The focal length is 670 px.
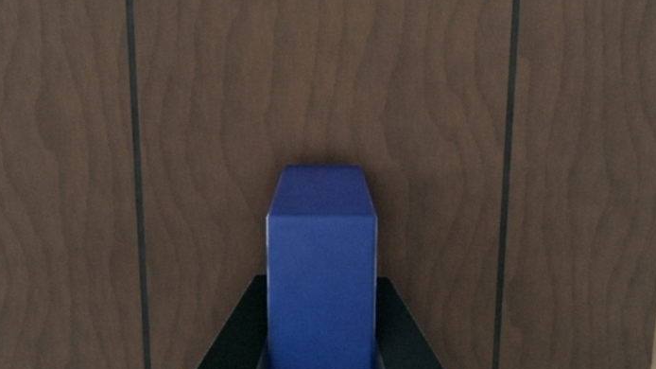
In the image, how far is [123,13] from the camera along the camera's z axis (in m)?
0.145

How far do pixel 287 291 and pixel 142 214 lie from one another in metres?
0.058

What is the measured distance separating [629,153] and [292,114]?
0.252 ft

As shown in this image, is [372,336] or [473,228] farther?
[473,228]

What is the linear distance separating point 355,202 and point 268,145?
0.041 meters

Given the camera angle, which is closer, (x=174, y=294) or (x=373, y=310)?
(x=373, y=310)

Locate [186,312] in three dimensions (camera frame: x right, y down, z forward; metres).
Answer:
(-0.034, 0.030, 0.159)

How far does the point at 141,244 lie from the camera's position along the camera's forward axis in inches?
6.12

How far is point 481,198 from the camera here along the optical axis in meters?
0.154

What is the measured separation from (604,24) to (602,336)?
0.073m

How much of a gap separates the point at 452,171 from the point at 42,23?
0.096m

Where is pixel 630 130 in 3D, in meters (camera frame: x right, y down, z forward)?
(0.068, -0.012, 0.151)

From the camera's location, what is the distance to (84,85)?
0.485 ft

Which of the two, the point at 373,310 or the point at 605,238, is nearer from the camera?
the point at 373,310

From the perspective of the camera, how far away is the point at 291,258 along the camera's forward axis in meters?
0.109

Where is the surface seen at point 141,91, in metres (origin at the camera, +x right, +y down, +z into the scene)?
(-0.042, -0.021, 0.148)

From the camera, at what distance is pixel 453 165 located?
0.152 m

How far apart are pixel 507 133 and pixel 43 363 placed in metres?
0.122

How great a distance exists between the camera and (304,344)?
0.112 metres

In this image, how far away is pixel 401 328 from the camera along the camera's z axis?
118 millimetres

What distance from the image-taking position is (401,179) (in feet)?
0.501
